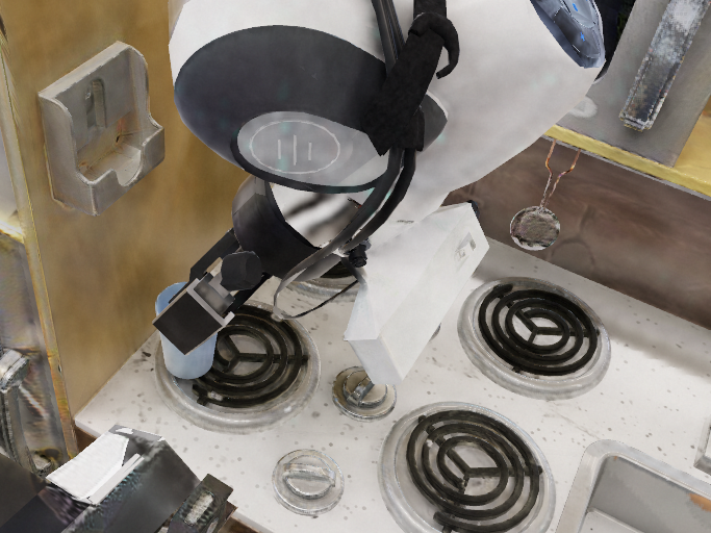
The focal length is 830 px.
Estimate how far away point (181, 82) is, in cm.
31.6
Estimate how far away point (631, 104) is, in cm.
47.4
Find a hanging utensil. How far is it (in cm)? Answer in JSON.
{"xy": [539, 220], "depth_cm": 72.0}
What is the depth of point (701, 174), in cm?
51.6
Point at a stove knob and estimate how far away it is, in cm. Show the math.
Pixel: (312, 480)
Edge pixels: (291, 460), (325, 494)
Size in pixels = √((325 - 291)² + (494 - 460)²) = 48 px
Physical size ≈ 3.6 cm
Distance = focal length · physical size / size in pixels = 830 · 3.6 / 48 = 62.2 cm
